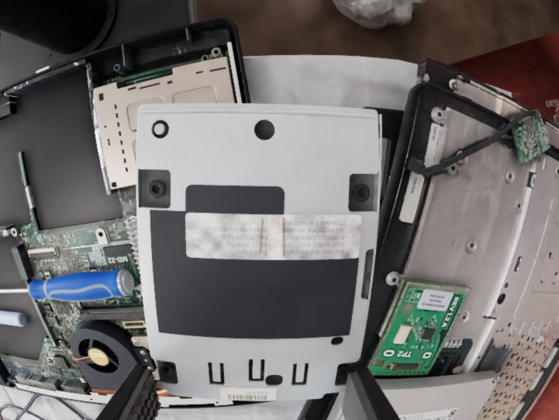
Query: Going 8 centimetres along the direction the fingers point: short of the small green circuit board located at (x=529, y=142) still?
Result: No.
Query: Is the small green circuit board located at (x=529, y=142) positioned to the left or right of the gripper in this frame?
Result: right
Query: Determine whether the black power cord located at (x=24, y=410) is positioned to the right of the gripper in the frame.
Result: No.
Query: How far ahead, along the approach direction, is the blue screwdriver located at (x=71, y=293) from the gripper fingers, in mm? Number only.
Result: 71
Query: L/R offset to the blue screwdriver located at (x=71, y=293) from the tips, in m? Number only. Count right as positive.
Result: -0.125
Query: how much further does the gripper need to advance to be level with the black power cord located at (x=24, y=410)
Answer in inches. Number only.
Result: 3.3
